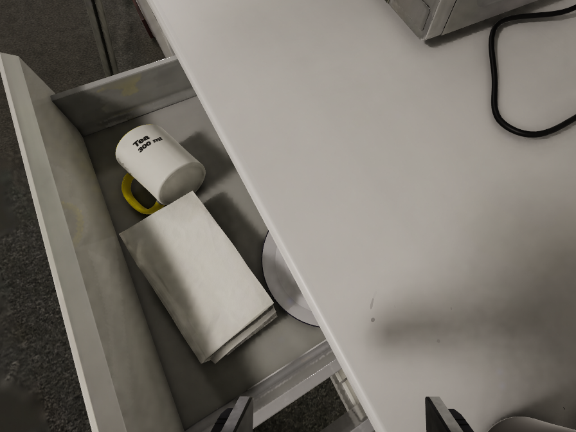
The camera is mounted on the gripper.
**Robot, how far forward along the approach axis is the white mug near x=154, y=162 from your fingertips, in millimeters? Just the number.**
251

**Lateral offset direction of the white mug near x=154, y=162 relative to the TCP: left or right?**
left

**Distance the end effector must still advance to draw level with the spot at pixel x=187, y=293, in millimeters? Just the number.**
244

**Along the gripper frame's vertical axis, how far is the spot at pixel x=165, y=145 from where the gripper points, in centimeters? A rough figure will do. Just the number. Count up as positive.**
22

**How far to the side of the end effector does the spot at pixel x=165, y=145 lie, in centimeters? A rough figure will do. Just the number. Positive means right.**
-24

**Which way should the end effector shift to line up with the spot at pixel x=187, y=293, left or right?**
left

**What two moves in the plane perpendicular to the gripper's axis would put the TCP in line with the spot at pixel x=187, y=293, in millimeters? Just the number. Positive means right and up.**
(-188, 14)

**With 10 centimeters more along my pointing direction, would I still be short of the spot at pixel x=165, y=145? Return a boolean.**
True

